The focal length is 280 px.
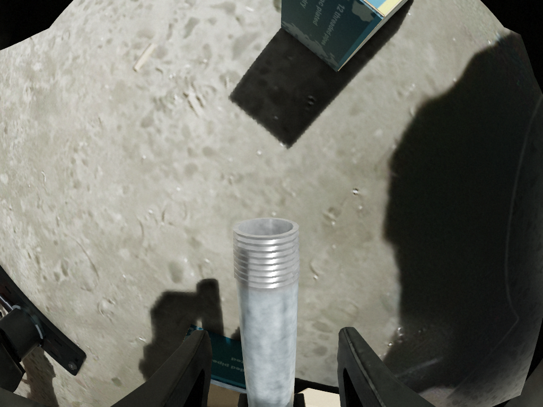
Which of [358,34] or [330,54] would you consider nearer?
[358,34]

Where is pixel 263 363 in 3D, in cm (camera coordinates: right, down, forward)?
(-0.3, 5.1, 7.9)

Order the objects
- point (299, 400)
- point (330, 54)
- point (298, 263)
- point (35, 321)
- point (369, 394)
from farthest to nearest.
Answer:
1. point (35, 321)
2. point (330, 54)
3. point (299, 400)
4. point (298, 263)
5. point (369, 394)

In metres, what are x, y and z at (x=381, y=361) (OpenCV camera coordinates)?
(0.032, 0.047, 0.068)

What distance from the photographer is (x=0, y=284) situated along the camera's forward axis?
10.12 inches

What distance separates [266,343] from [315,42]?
0.195 m

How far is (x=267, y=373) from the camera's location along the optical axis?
8.0 centimetres

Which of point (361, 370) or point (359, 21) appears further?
point (359, 21)

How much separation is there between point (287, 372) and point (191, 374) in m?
0.033

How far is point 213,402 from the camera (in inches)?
11.33

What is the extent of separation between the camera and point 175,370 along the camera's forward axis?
0.066m

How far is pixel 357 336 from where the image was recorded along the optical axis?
0.084 meters

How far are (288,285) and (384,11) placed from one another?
12.1 centimetres

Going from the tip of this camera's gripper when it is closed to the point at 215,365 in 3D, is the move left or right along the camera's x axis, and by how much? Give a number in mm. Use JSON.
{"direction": "left", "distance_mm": 52}

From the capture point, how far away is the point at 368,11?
0.102 m

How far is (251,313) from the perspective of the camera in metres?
0.076

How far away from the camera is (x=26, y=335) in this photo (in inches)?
9.19

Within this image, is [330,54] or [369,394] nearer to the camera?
[369,394]

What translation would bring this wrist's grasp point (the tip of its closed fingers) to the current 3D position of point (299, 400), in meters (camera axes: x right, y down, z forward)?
(0.011, 0.037, 0.007)

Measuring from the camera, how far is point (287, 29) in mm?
194

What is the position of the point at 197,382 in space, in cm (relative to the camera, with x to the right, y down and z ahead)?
(-2.6, 6.3, 8.1)

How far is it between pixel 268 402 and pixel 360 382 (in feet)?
0.131

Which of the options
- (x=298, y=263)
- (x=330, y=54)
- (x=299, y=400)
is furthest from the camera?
(x=330, y=54)

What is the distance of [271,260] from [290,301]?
0.052 ft

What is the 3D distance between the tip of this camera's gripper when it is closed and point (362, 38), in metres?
0.154

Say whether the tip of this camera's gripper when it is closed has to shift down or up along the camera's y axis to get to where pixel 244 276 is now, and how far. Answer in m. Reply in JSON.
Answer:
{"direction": "up", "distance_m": 0.031}
